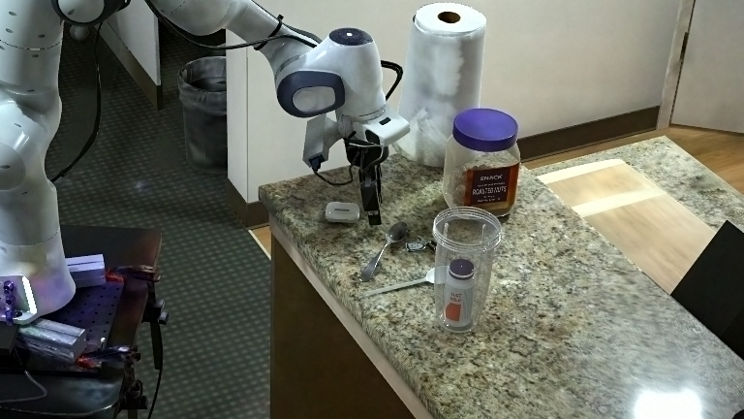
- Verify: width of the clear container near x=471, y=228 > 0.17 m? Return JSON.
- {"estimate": false}
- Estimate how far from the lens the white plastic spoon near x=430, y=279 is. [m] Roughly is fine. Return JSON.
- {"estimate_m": 2.2}
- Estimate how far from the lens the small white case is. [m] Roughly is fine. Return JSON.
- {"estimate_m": 2.3}
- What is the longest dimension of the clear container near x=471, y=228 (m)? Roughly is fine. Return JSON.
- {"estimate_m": 0.2}
